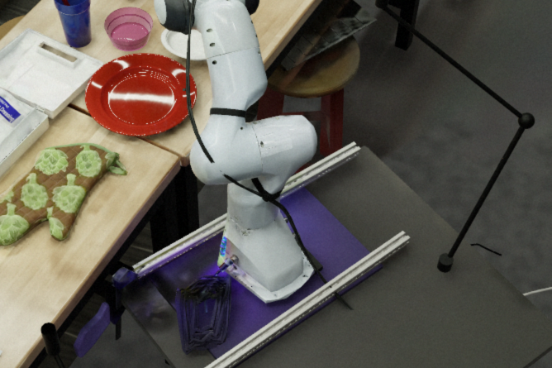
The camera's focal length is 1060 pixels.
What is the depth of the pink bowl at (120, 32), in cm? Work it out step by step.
Actual size ≈ 11.4 cm
Edge pixels: (105, 28), (151, 28)
Size in the image = 151 − 105 = 46 px
Distance from the camera = focal length × actual size / size in the image = 1060 × 11.4 / 46 = 262.7 cm
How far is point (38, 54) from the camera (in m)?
2.572
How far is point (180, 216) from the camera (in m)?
2.598
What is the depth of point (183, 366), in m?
2.219
